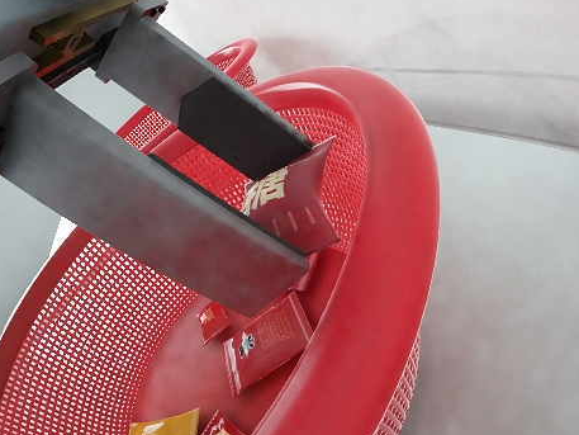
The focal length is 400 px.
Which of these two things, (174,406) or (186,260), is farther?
(174,406)

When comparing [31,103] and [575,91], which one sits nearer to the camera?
[31,103]

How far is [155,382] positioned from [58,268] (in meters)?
0.129

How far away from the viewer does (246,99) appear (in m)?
0.151

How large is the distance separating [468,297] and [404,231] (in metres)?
0.140

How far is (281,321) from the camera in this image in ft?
0.827

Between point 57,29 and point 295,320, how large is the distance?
210 millimetres

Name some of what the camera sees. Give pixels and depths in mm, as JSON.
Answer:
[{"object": "small bright red candy", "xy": [214, 313], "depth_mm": 301}, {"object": "red candy packet", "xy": [293, 217], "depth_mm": 124}, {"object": "yellow candy packet", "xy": [181, 428], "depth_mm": 237}]

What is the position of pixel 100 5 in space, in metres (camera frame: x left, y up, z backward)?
(0.068, 0.073, -0.116)

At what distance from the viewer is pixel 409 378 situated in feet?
0.503

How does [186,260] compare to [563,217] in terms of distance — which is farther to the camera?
[563,217]

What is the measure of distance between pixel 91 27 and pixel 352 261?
0.420 ft

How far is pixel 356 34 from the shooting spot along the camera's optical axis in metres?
0.362

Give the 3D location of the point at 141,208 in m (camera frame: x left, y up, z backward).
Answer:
(0.037, 0.002, -0.096)

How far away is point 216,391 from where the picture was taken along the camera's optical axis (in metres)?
0.259

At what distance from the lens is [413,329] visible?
0.079 meters

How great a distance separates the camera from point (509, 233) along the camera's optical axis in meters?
0.214

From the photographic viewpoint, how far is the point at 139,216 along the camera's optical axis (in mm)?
98
